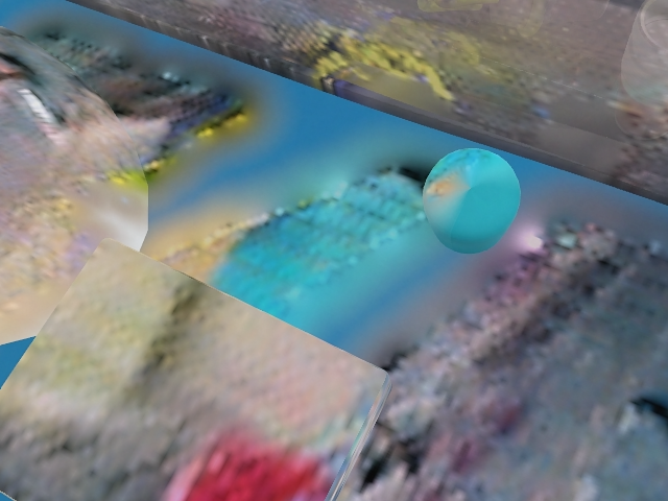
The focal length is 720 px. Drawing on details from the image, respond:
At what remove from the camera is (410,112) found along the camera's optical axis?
0.746 m

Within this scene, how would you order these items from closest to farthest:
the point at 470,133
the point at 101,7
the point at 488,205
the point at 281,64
the point at 488,205 < the point at 470,133 < the point at 281,64 < the point at 101,7

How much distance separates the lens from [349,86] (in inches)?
30.15

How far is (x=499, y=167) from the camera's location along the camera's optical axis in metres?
0.649

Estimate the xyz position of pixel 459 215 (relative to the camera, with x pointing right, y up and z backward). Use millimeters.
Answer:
(112, 31, -640)

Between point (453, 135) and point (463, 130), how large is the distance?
18 millimetres

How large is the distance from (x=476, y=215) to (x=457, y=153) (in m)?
0.065

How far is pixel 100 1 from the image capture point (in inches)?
34.29

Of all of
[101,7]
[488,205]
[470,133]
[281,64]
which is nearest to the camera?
[488,205]

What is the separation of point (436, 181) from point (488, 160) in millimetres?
51

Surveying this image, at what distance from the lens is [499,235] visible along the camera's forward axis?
65.0cm

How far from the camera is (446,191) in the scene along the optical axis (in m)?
0.652

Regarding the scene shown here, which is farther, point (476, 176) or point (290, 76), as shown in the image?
point (290, 76)

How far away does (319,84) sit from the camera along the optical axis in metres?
0.784

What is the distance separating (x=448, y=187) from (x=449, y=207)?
2.0 centimetres

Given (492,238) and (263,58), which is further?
(263,58)

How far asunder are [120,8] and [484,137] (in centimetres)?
46.6

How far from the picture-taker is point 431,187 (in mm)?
657

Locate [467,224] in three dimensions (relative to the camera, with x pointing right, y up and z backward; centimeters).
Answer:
(11.8, 2.3, -63.5)

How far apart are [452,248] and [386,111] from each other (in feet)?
0.581

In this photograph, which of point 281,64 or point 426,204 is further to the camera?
point 281,64

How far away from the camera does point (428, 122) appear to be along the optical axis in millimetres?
748

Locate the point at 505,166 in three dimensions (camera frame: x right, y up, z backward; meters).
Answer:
(0.156, 0.076, -0.649)
